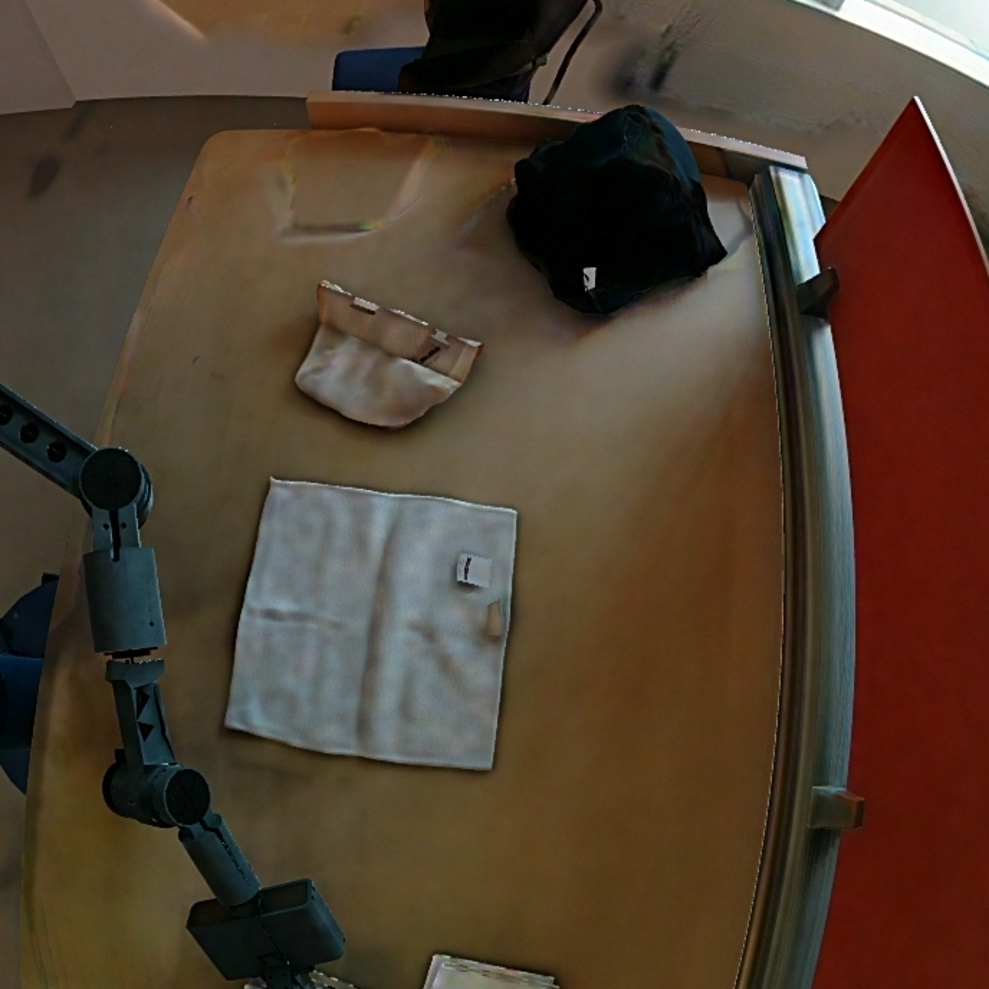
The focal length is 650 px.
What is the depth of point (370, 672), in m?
0.695
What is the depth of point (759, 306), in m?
0.864
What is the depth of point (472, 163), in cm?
95.1
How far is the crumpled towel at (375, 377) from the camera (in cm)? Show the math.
True size ≈ 14.6 cm
Edges: (358, 420), (402, 312)
Size in the image = √((402 − 358)² + (420 − 312)²) = 117 px
Distance from the camera = focal length × true size ÷ size in the image = 650 × 14.6 ÷ 117 = 81.1 cm
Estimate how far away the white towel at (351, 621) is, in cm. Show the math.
True size ≈ 30.4 cm
Edges: (241, 608), (505, 641)
Size in the image = √((505 − 241)² + (641 − 608)²) = 266 px
Distance from the camera = focal length × true size ÷ size in the image = 650 × 30.4 ÷ 266 = 74.3 cm
